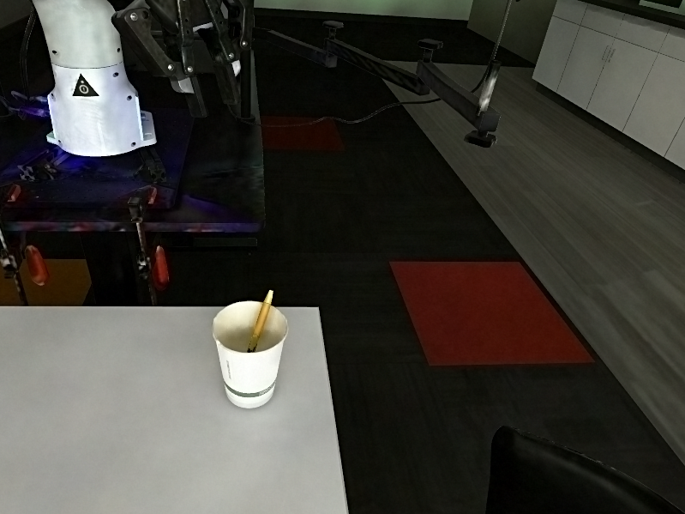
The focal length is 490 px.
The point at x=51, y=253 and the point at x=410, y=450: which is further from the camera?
The point at x=51, y=253
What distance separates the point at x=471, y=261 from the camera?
2.26 m
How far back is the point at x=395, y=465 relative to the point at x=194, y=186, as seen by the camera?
0.50 m
